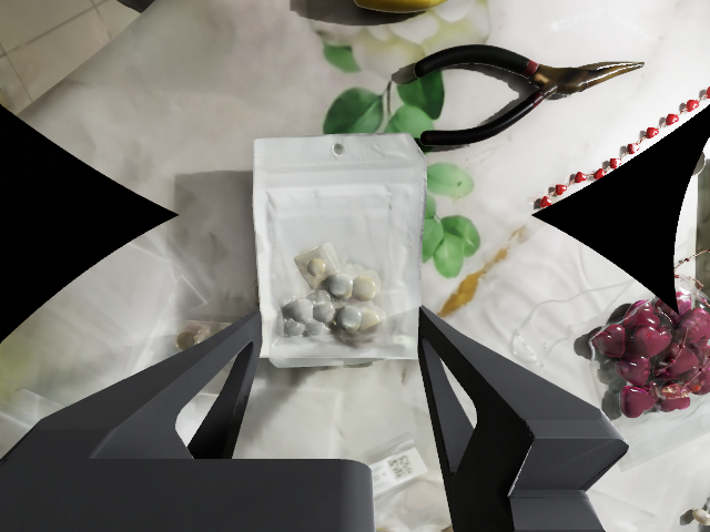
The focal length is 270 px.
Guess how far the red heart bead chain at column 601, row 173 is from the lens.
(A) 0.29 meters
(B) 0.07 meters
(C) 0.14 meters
C
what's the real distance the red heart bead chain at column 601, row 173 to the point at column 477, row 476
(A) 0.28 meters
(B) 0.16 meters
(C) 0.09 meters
B
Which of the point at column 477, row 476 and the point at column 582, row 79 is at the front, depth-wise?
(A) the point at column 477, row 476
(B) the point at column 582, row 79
A
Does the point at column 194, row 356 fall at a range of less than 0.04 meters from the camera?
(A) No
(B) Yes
A
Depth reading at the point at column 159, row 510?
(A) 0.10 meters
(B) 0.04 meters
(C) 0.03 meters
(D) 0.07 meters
B
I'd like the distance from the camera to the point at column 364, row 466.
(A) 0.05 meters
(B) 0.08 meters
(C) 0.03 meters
A
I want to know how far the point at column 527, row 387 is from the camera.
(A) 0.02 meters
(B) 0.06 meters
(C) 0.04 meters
B
